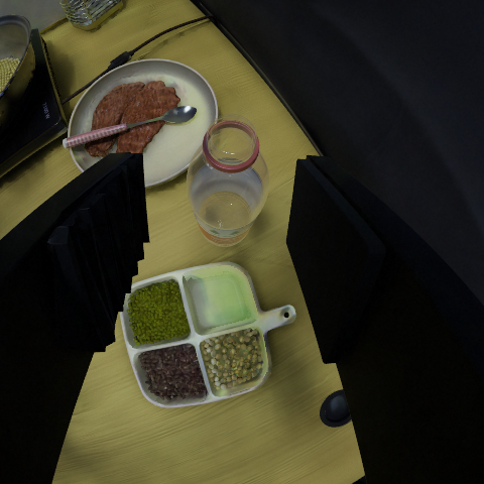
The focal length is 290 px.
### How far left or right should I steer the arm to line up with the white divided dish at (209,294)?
My estimate is 14 millimetres left.

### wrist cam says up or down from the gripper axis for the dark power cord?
Up, in its own frame.

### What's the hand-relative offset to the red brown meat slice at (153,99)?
Roughly 96 millimetres left, 12 millimetres up and 343 millimetres forward.

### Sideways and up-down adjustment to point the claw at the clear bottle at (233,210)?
Move 9 millimetres right and 48 millimetres down.

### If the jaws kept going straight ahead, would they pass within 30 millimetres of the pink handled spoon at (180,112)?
No

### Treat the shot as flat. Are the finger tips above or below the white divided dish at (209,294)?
The finger tips appear above the white divided dish at (209,294) in the shot.

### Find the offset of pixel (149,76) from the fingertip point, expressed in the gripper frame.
111 millimetres left, 48 millimetres up and 386 millimetres forward in the gripper frame.

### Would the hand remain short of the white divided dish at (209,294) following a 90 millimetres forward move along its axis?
Yes

